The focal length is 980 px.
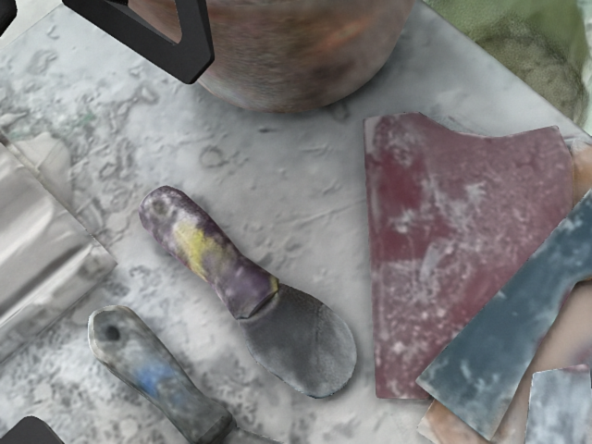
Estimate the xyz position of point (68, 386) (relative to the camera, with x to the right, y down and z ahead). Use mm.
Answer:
(-138, 100, 592)

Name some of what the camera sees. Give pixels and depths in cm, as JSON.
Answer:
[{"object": "dark blue scraper", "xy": [480, 365], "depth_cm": 55.6}, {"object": "putty knife", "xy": [114, 324], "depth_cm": 56.9}, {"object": "purple handled scraper", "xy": [280, 326], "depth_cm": 57.9}, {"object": "dark red sheet", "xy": [464, 211], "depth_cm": 59.4}]

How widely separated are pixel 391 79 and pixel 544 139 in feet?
0.369

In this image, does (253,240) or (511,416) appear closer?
(511,416)

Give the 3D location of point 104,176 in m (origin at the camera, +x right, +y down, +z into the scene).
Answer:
(-0.127, -0.030, 0.647)

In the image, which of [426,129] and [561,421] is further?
[426,129]

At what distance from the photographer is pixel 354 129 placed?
0.642 metres

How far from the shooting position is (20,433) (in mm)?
438

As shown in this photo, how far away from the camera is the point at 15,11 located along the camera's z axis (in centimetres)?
26.8

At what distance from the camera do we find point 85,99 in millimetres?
673

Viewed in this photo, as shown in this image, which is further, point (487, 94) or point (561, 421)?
point (487, 94)

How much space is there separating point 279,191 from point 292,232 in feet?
0.101

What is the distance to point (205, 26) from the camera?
34.7 centimetres

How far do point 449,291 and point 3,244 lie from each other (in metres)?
0.278

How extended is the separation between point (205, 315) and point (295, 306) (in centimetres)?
5.8

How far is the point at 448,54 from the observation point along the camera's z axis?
2.155 ft

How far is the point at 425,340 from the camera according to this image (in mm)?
572

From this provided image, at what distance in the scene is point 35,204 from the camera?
0.625 m
